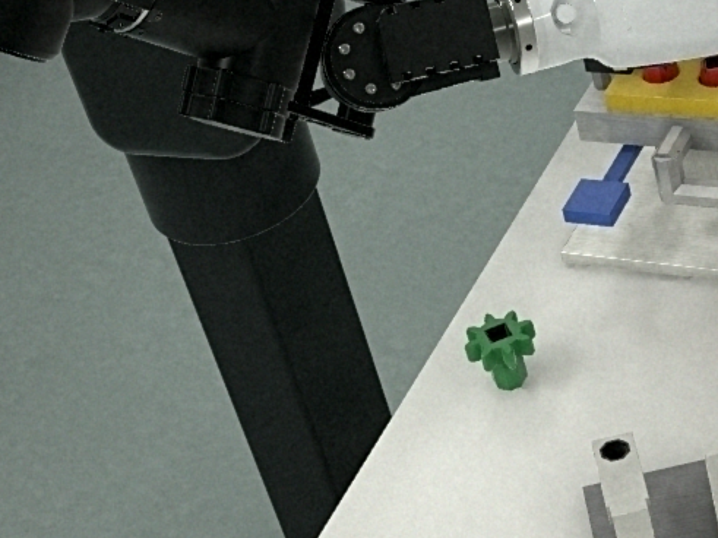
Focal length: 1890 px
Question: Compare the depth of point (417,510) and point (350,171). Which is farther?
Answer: point (350,171)

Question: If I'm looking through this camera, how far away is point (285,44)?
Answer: 1028 mm

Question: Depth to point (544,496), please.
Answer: 1155 mm

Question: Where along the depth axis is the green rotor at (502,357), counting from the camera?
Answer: 1213 mm

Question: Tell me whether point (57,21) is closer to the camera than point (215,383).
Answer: yes

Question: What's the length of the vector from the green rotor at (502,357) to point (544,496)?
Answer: 103 mm

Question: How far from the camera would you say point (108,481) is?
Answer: 2426 mm

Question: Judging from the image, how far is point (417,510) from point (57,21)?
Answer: 404 mm

